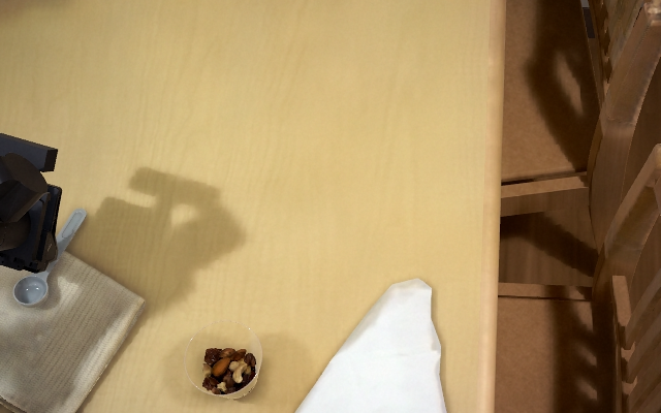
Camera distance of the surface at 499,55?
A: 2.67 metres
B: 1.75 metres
B
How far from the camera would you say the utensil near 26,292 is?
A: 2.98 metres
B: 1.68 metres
B
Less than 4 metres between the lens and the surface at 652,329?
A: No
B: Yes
B
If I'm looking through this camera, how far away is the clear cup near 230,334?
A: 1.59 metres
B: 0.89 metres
A
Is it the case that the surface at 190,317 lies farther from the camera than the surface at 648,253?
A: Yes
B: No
B
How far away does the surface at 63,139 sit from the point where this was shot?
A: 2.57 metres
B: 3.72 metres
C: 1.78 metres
C
